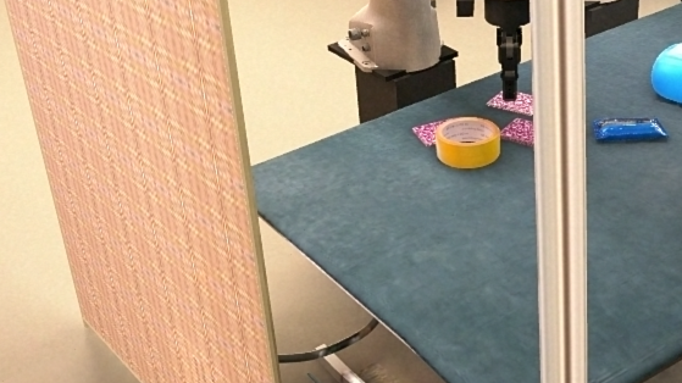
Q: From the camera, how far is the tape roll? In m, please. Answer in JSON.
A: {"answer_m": 1.64}
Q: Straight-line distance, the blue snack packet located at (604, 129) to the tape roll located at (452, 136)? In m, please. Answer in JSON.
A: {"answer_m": 0.24}
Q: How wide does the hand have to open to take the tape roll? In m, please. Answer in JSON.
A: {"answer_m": 0.10}
